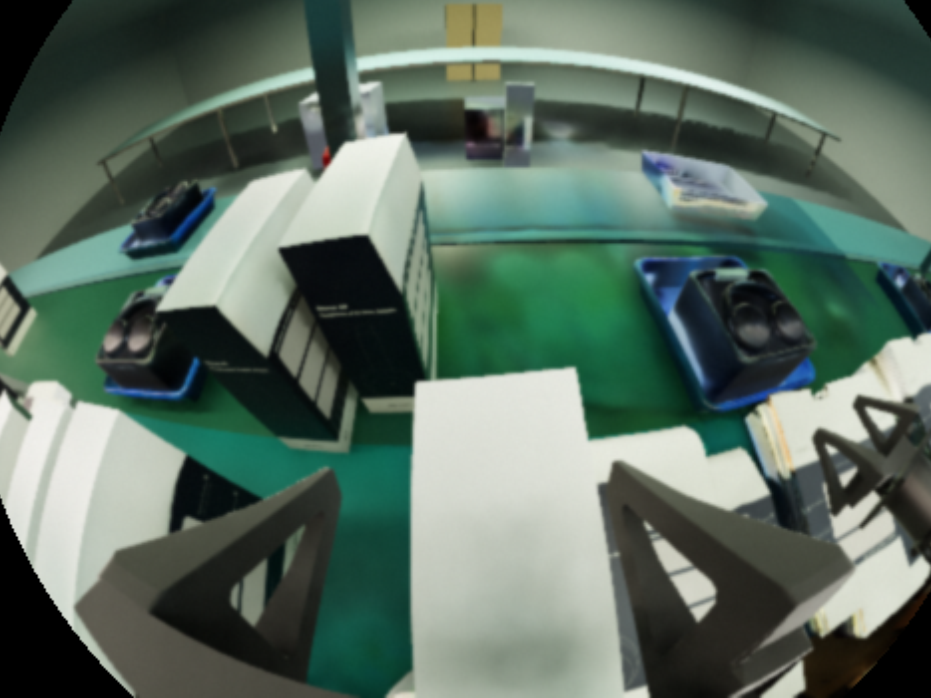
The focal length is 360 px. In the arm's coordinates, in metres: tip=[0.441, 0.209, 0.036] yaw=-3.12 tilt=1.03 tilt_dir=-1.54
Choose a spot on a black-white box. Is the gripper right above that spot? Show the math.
Black-white box: at (359, 204)
Going straight down, the gripper lands at: (475, 510)
Gap right in the picture ≈ -0.105 m
Gap up in the picture ≈ 0.243 m
Picture right, in the arm's axes = (cos(yaw), sin(yaw)) = (cos(-3.12), sin(-3.12)) = (-1.000, -0.022)
Picture up, in the arm's axes = (-sin(yaw), cos(yaw)) = (0.022, -1.000)
Move = gap right · picture right + gap up · picture up = -0.105 · (-1.000, -0.022) + 0.243 · (0.022, -1.000) = (0.110, -0.241) m
Target = tip + move = (0.441, 0.209) + (0.110, -0.241) = (0.551, -0.032) m
Distance to move = √(0.110² + (-0.241)²) = 0.265 m
Lined up (within 0.02 m)? 0.265 ≥ 0.02, so no
